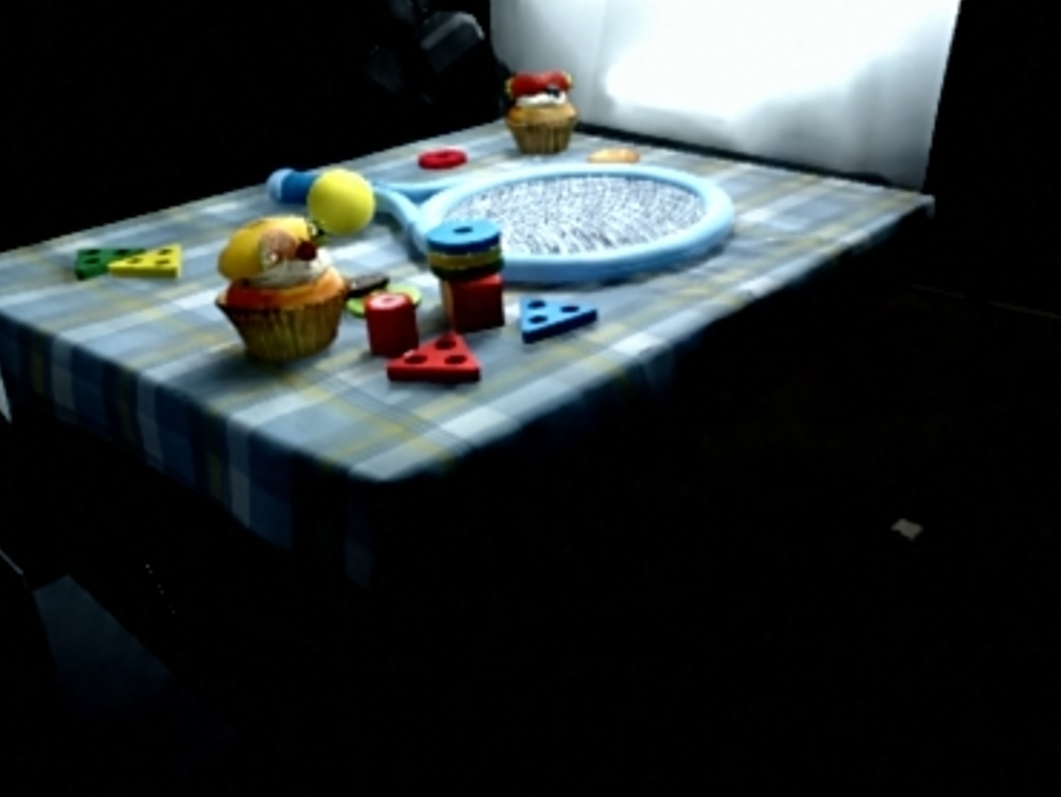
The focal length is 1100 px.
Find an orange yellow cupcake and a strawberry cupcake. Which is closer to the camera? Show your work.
Orange yellow cupcake: pixel (276, 290), depth: about 59.8 cm
Strawberry cupcake: pixel (529, 124), depth: about 98.1 cm
Compare the depths: 59.8 < 98.1
Closer: orange yellow cupcake
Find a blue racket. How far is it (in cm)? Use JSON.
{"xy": [615, 179], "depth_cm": 88.6}
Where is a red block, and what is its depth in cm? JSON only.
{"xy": [465, 296], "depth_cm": 63.1}
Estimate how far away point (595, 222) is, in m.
0.788
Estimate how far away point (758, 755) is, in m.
1.317
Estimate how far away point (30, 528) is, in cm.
122.4
